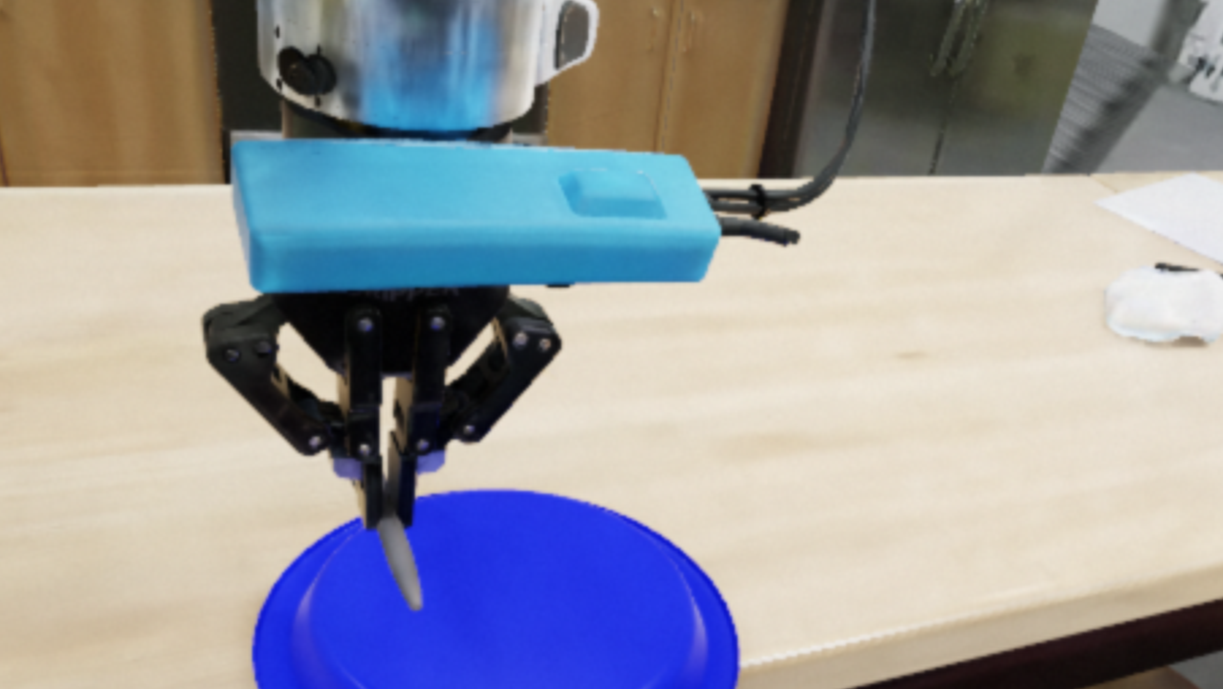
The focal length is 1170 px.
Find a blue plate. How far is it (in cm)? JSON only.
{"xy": [522, 684], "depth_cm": 49.7}
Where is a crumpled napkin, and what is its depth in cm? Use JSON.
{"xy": [1167, 302], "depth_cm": 96.2}
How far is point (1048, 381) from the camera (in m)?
0.869
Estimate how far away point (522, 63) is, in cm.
37.1
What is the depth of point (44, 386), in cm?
65.4
